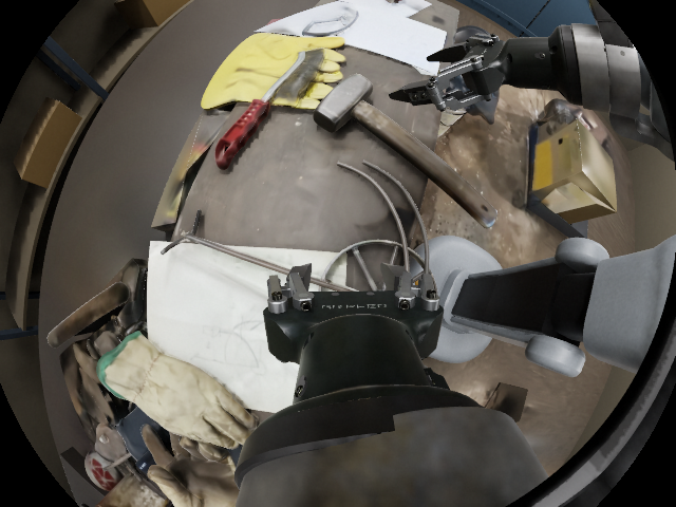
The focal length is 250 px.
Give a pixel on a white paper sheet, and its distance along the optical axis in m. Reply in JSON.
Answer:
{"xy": [369, 30], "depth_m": 0.358}

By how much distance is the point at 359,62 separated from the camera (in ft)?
1.15

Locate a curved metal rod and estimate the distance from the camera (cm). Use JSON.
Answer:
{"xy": [371, 180], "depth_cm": 32.0}

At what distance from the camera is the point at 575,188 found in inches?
32.14

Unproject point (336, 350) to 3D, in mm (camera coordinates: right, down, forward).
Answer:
(0, 30, 73)

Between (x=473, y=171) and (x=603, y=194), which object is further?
(x=473, y=171)

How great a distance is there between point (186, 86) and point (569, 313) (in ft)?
2.88

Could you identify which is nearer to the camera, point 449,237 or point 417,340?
point 417,340

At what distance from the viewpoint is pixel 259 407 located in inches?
11.58

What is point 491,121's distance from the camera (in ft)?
3.21

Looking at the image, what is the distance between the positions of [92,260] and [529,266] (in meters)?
1.01

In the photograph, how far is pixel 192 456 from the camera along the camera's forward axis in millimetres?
233

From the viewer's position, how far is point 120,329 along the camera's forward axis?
0.955 ft

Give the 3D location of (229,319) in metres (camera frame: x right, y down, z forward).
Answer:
(-0.144, 0.088, 0.303)

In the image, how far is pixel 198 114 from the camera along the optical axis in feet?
1.22

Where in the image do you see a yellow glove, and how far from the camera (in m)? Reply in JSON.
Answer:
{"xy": [267, 63], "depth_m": 0.323}

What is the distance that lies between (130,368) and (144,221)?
0.836 ft

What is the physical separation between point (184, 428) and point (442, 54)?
56.3cm

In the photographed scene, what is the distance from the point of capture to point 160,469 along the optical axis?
16.6cm

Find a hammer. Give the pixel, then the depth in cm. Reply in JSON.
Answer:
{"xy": [401, 143], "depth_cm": 31.3}

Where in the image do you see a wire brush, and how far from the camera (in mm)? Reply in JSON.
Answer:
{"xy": [310, 61], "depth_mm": 318}

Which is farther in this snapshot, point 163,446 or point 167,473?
point 163,446

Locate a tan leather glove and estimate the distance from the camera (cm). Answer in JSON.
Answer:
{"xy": [152, 389], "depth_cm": 22.2}
